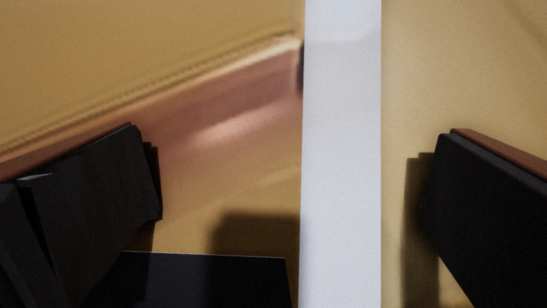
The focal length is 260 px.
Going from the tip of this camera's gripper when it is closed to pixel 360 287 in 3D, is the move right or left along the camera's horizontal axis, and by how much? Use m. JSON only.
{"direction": "right", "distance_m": 0.021}

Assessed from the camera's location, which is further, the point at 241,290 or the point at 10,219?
the point at 241,290

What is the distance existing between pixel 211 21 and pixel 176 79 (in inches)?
0.79

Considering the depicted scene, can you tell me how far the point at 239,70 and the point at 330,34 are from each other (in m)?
0.028

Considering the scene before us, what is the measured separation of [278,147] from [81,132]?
0.061m

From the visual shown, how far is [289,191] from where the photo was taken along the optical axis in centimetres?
7.1

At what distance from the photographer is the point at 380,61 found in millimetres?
72

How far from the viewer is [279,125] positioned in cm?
7.3

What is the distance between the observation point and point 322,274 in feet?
0.232

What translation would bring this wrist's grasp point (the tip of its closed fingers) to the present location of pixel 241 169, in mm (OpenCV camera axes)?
(-12, -1, 6)

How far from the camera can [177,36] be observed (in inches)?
3.06

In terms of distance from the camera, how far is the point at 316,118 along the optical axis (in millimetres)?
73

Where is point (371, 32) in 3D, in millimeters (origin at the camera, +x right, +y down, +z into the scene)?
(28, -34, 73)

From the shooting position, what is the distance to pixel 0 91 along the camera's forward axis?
0.084 metres

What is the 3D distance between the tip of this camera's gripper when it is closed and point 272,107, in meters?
0.020

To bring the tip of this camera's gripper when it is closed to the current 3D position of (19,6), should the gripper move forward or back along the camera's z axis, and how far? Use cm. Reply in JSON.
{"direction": "forward", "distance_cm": 1.8}

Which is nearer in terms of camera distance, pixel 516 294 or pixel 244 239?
pixel 516 294

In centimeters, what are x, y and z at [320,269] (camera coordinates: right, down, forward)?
(1.3, 3.2, 7.1)

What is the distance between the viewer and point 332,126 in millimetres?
73

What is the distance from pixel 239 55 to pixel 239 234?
0.051 m

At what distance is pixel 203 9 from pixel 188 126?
35 mm

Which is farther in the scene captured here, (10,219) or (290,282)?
(290,282)

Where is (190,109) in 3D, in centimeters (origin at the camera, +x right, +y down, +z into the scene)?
(-2.4, -1.3, 7.6)

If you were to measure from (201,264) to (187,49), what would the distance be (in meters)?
0.062

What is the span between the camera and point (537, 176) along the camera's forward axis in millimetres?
38
